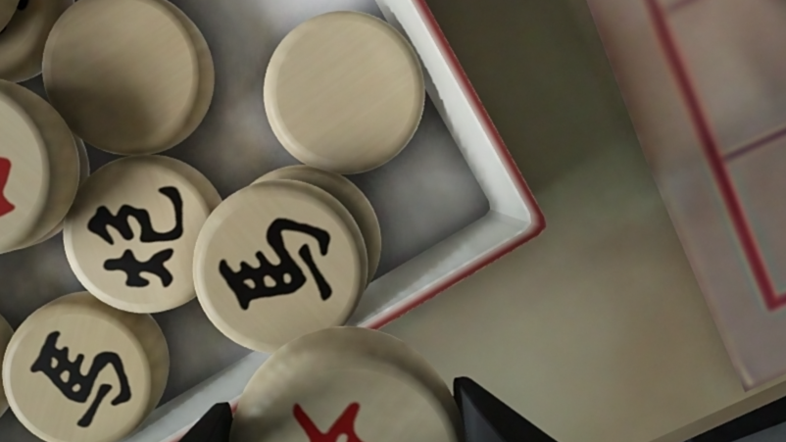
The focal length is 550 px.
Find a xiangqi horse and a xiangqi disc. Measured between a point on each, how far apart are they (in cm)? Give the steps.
Xiangqi horse: pixel (90, 386), depth ~ 15.9 cm
Xiangqi disc: pixel (105, 79), depth ~ 15.1 cm
Gap in the image plane ~ 8.7 cm
Depth gap = 15.9 - 15.1 = 0.8 cm
Straight-line distance = sqrt(gap in the image plane**2 + depth gap**2) = sqrt(8.7**2 + 0.8**2) = 8.7 cm
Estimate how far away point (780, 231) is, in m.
0.176
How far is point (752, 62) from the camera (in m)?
0.171
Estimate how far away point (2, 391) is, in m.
0.162
